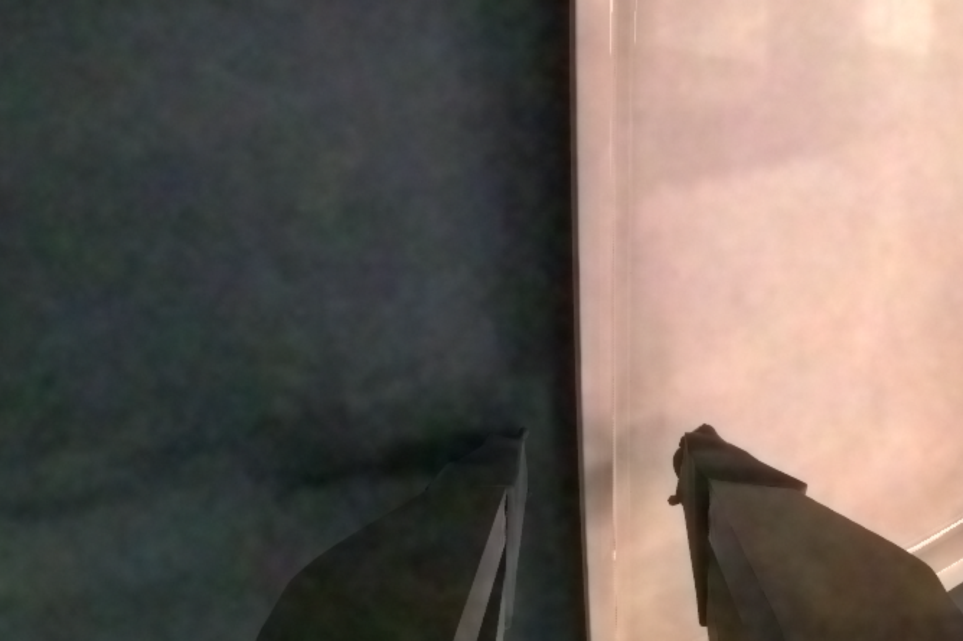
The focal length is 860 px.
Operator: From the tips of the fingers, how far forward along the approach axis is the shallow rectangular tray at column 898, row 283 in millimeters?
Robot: 35
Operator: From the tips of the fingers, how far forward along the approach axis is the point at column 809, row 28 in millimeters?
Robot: 24
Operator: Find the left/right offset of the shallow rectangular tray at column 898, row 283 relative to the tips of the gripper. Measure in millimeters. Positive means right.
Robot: 64
